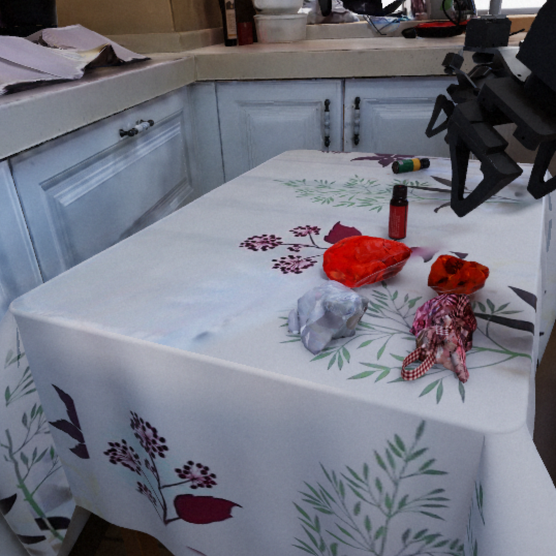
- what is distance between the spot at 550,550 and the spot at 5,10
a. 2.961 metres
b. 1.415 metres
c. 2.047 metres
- b.
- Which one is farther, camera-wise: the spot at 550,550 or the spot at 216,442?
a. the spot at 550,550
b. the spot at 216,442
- b.
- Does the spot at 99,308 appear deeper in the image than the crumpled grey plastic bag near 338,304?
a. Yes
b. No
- a.
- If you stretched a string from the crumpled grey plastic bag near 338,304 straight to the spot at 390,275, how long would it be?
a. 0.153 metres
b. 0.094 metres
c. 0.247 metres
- a.
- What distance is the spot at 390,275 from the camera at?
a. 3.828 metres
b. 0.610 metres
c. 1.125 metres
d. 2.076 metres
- b.
